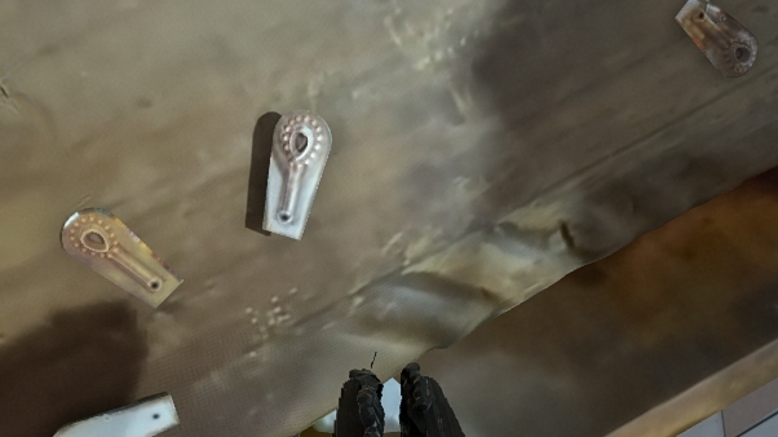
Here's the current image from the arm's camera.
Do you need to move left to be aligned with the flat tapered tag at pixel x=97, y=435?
Yes
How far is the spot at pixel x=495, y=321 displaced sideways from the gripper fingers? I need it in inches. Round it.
right by 3
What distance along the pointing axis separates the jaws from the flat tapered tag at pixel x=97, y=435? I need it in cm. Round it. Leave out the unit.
3
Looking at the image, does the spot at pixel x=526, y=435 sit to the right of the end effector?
Yes
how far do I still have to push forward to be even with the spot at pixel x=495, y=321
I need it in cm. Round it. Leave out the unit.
16
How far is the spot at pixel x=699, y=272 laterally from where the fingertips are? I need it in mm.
right by 165
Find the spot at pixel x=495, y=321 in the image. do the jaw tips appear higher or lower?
Lower
